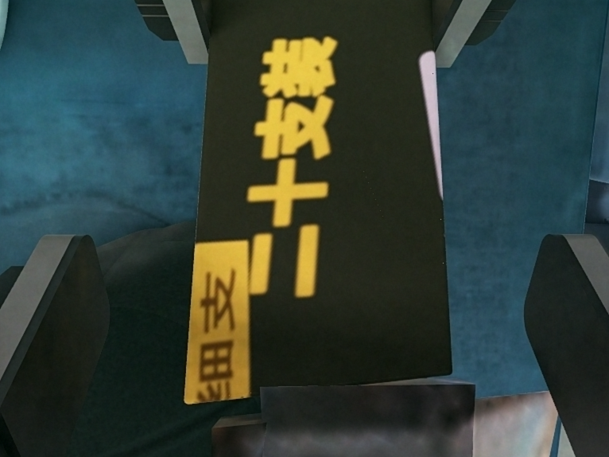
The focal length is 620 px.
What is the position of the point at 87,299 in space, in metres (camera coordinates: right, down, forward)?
(-0.036, 0.012, 0.103)

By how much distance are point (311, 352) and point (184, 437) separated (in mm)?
145

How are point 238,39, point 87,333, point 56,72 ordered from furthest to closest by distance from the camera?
point 56,72, point 238,39, point 87,333

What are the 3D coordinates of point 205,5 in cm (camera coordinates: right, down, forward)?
(-1.8, -4.1, 11.5)

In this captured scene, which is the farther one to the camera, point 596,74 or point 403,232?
point 596,74

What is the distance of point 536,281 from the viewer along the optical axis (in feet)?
0.356

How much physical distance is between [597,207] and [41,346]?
0.817 m

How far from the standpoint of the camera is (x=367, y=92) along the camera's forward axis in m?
0.122

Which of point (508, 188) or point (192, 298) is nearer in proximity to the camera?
point (192, 298)

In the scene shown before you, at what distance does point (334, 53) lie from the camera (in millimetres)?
123

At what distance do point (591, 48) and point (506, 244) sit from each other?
0.112 metres

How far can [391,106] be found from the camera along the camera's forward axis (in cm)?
12.1

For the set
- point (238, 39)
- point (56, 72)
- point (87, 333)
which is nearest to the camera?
point (87, 333)

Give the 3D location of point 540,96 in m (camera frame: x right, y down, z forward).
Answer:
(0.126, -0.070, 0.333)

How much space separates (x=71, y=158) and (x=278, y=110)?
24.6 cm

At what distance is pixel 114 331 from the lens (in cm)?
24.1

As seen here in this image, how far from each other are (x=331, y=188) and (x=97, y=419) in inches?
6.26

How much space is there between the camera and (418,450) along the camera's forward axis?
11.0 cm

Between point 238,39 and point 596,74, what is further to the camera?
point 596,74

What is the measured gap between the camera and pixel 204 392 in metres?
0.112

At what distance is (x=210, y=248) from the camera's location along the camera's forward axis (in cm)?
11.6

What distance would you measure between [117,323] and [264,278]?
0.146 meters

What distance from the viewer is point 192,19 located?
0.380ft
